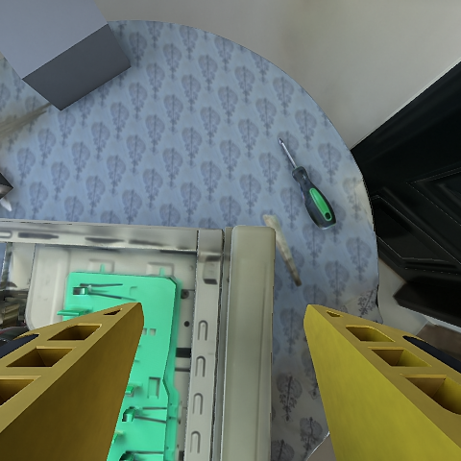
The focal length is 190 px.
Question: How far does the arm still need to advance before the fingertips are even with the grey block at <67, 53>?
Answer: About 29.8 centimeters.

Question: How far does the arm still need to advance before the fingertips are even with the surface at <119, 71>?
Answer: About 35.8 centimeters.

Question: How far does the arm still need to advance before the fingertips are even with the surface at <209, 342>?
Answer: About 2.2 centimeters.

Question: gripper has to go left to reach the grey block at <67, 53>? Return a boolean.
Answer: True

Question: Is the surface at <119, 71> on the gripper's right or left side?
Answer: Left.

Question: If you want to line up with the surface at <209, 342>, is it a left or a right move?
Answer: Left.

